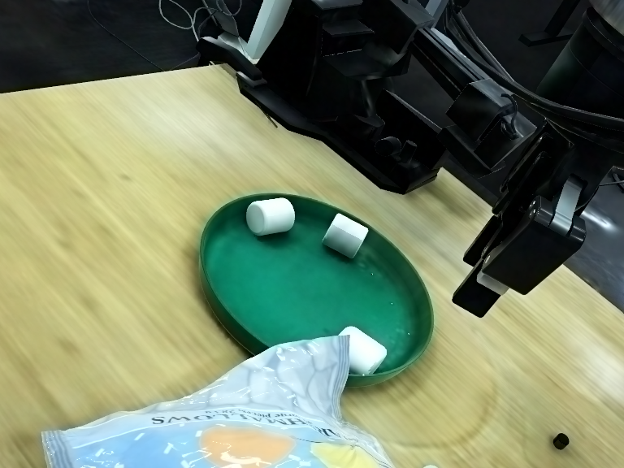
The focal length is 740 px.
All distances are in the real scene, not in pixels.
Operator: What's the spatial distance between the spot at pixel x=279, y=296 and the spot at pixel x=146, y=209?
Robot: Roughly 12.2 cm in a straight line.
Operator: Is the spot at pixel x=171, y=63 or is the spot at pixel x=146, y=209 the farther one from the camera?
Robot: I think the spot at pixel x=171, y=63.
Operator: what is distance of the spot at pixel x=7, y=28 to the camera
Robot: Depth: 208.6 cm.
Operator: Is it the case that the spot at pixel x=152, y=177 lies farther from the camera than the spot at pixel x=517, y=218?
Robot: Yep
Operator: Is it the case that the spot at pixel x=279, y=296 lies farther from the camera than the spot at pixel x=438, y=249?
Robot: Nope
Operator: If you stretched a string from the spot at pixel x=152, y=177 straight to the spot at pixel x=438, y=249, how long would it be?
Robot: That's roughly 26.3 cm.
Operator: Distance, the spot at pixel x=517, y=218 to the spot at pixel x=171, y=63?
Robot: About 203.7 cm, straight-line.
